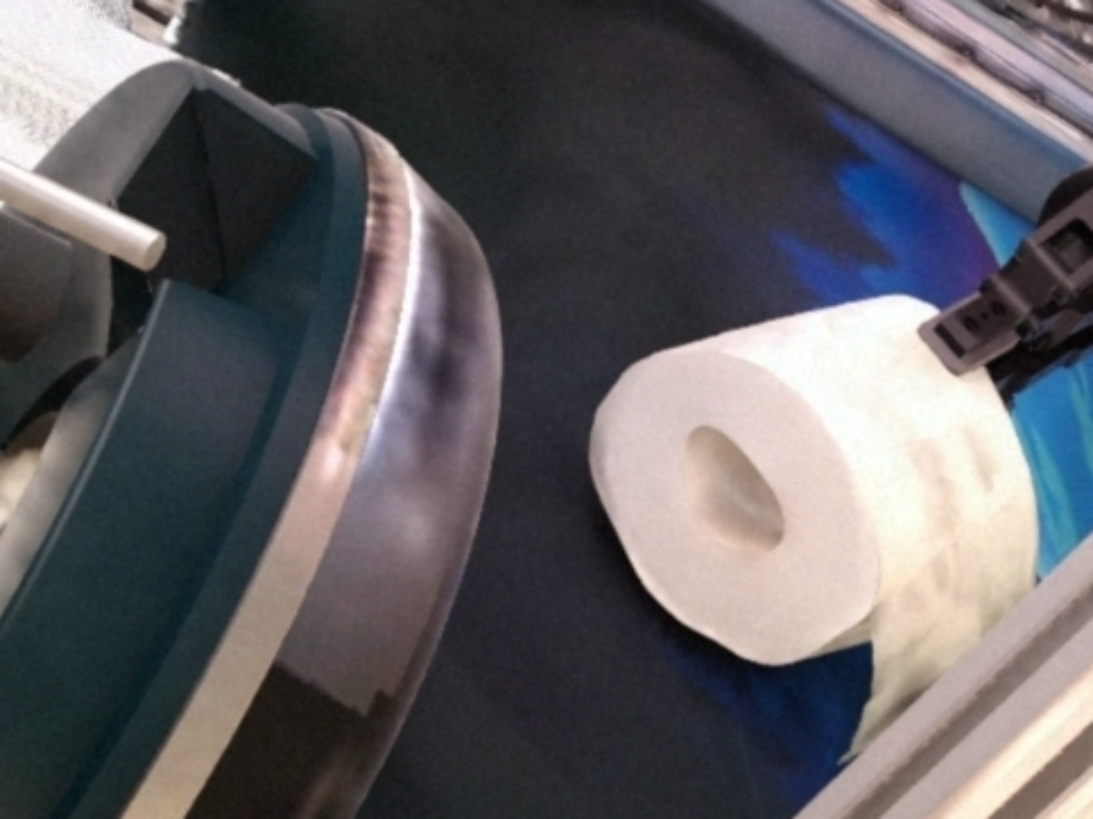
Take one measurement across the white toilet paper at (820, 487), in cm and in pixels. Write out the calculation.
Physical span ≈ 12.4 cm
Edge pixels: (682, 621), (945, 369)
Span in pixels = √((945 − 682)² + (621 − 369)²) = 364 px
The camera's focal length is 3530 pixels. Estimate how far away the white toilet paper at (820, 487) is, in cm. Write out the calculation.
Distance = focal length × physical span ÷ span in pixels = 3530 × 12.4 ÷ 364 = 120.3 cm
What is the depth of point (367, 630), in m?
0.657
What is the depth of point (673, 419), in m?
1.151
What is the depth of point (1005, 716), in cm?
66.9
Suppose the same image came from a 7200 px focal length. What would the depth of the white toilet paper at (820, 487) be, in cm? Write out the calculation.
Distance = focal length × physical span ÷ span in pixels = 7200 × 12.4 ÷ 364 = 245.3 cm
